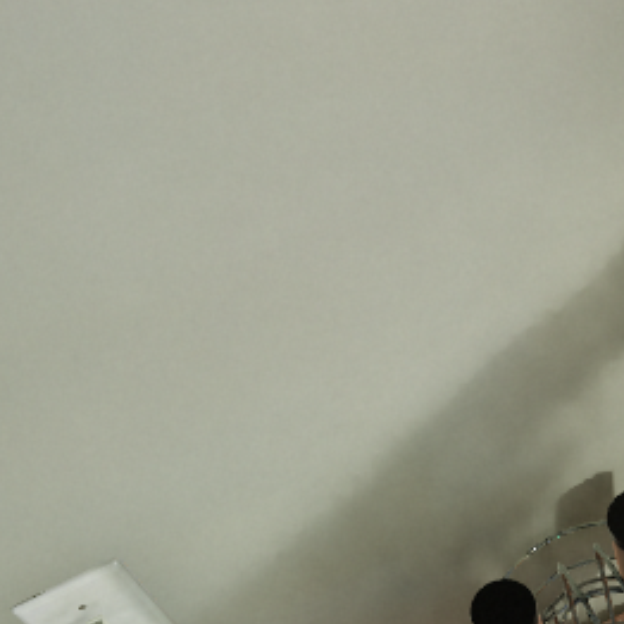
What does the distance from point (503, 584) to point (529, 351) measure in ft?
0.60

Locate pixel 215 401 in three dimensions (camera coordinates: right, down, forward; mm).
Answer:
(-52, 48, 848)

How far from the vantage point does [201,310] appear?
0.79m

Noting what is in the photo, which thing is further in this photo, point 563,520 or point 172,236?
point 563,520

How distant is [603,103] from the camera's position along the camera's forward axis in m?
0.78

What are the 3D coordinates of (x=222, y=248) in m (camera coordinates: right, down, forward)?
(-0.042, -0.030, 0.760)

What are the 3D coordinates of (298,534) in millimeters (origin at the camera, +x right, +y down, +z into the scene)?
(-8, 140, 986)

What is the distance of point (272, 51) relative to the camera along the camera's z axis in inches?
26.73

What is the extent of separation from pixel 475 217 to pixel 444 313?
7.2cm

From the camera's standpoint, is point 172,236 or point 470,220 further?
point 470,220

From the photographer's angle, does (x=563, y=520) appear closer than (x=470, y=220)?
No

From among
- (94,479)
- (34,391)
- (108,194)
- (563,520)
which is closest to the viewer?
(108,194)

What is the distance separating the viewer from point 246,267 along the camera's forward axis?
2.547ft

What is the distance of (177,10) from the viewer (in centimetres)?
64.5

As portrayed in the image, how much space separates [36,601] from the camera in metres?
0.93

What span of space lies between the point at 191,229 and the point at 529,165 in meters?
0.18

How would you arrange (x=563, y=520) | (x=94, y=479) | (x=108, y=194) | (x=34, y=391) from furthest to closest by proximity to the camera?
1. (x=563, y=520)
2. (x=94, y=479)
3. (x=34, y=391)
4. (x=108, y=194)

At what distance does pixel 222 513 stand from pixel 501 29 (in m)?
0.35

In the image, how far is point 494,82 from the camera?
743 mm

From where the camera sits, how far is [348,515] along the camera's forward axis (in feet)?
3.25

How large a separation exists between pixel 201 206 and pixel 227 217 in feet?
0.06

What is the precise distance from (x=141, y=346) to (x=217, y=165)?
0.390ft

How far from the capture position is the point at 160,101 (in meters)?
0.68
